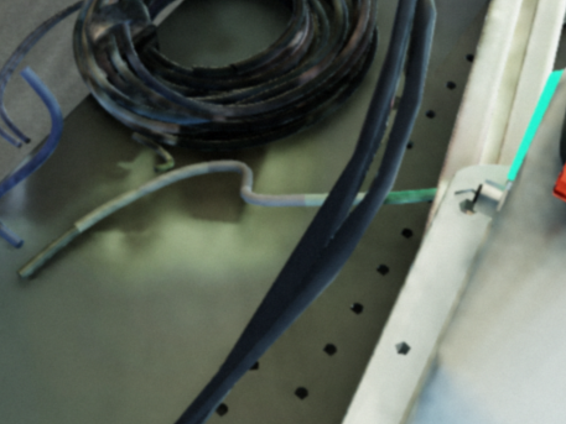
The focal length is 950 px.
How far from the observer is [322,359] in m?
0.43

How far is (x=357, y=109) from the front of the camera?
1.745 ft

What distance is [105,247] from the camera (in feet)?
1.55

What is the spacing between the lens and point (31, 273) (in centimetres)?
46.2

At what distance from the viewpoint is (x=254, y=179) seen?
501 mm

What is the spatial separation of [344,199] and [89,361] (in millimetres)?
241

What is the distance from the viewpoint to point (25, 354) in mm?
438

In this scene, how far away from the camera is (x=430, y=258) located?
1.271 ft

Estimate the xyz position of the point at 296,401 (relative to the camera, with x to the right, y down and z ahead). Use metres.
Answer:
(0.006, 0.083, 0.415)

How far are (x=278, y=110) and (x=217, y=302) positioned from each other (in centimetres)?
10.8

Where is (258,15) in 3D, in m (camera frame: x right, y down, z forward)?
(-0.015, -0.117, 0.570)

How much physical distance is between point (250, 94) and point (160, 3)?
0.10m

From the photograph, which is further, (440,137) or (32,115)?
(32,115)

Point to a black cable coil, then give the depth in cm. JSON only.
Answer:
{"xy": [124, 31], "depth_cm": 49.9}

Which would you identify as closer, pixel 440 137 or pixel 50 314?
pixel 50 314

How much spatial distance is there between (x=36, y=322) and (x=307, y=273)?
0.765 feet

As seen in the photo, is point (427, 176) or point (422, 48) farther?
point (427, 176)

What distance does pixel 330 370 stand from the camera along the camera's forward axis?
0.42m
